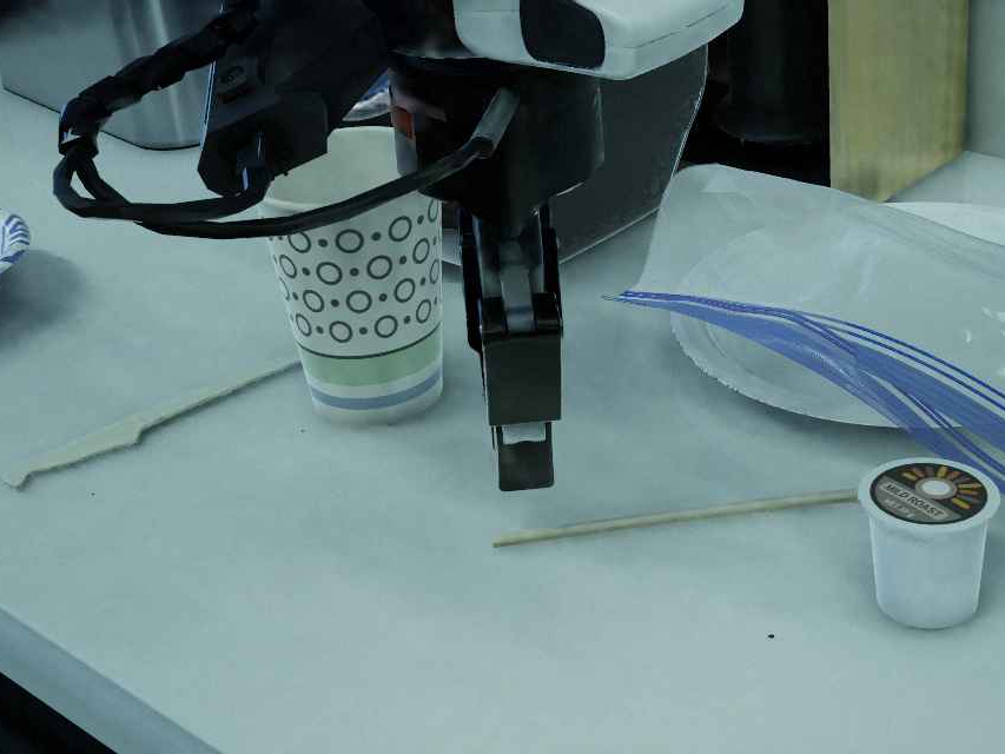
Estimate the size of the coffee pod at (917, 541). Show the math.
Physical size ≈ 6.2 cm
Opposite edges: (900, 621), (937, 458)
Size in the image = √((937 - 900)² + (621 - 458)²) = 167 px
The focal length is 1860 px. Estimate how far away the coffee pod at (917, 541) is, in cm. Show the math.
Depth = focal length · physical size / size in the image = 1860 · 6.2 / 167 = 69.1 cm
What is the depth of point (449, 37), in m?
0.602
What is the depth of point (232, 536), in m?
0.769
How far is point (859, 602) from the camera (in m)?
0.691
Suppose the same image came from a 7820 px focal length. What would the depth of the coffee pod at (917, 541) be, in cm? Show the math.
Depth = focal length · physical size / size in the image = 7820 · 6.2 / 167 = 290.3 cm
